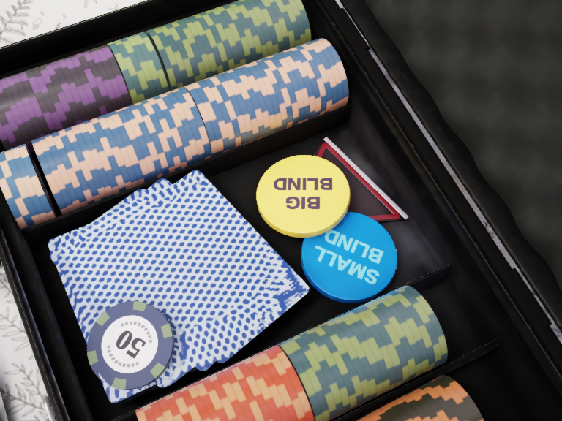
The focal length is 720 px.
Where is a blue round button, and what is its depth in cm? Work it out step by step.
Location: (368, 248)
Edges: (311, 284), (390, 236)
Size in pixels = sqrt((390 - 311)^2 + (284 - 236)^2) = 92 px
Actual size: about 4.9 cm
Depth = focal length * actual size / size in pixels = 720 * 4.9 / 92 = 38.3 cm
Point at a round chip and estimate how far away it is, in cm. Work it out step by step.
Location: (132, 338)
Edges: (130, 301), (130, 389)
Size in pixels = 389 - 301 = 88 px
Actual size: about 4.0 cm
Depth = focal length * actual size / size in pixels = 720 * 4.0 / 88 = 32.7 cm
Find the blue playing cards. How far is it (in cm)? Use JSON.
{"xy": [99, 259], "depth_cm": 34.6}
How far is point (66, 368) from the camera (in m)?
0.32
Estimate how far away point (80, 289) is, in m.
0.34
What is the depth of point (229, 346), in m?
0.33
